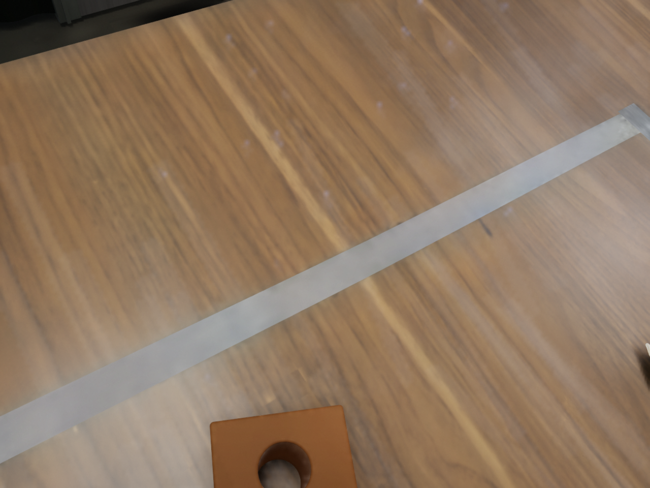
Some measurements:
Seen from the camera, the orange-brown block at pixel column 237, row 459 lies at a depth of 21.6 cm.
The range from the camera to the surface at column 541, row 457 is 27.3 cm.
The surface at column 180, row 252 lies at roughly 30.1 cm from the camera.
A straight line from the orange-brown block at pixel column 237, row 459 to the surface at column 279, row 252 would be 12.0 cm long.
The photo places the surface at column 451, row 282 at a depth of 31.4 cm.
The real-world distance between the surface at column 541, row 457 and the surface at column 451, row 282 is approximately 9.6 cm.
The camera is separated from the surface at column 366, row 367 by 28.4 cm.
